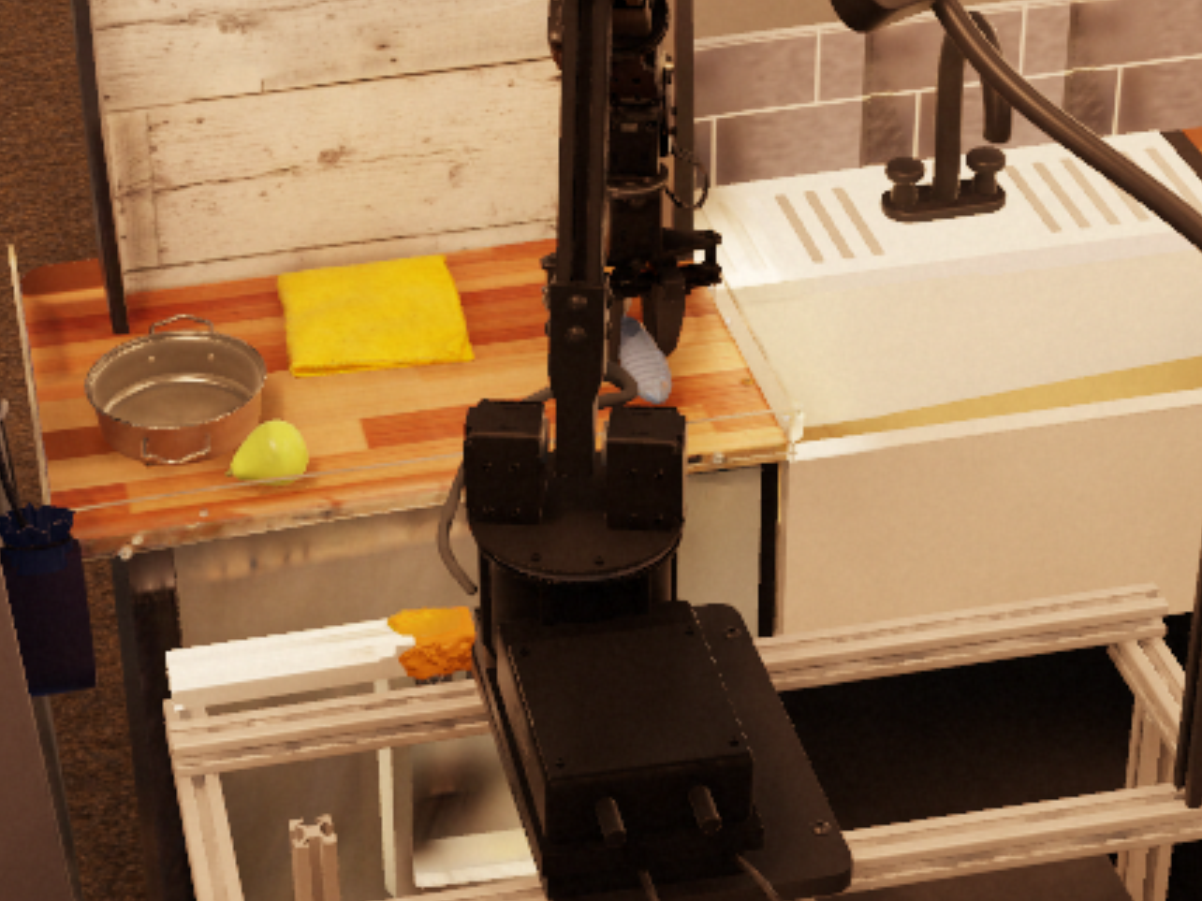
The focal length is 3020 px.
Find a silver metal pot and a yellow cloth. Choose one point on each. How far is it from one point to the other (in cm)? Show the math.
Silver metal pot: pixel (209, 414), depth ≈ 166.2 cm
Yellow cloth: pixel (346, 321), depth ≈ 172.5 cm
Gap across the image ≈ 9.2 cm
Depth gap = 172.5 − 166.2 = 6.3 cm
Total distance = √(gap across the image² + depth gap²) = √(9.2² + 6.3²) = 11.2 cm
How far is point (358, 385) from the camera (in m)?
1.68
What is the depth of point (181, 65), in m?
1.71
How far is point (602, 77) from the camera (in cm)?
129.9
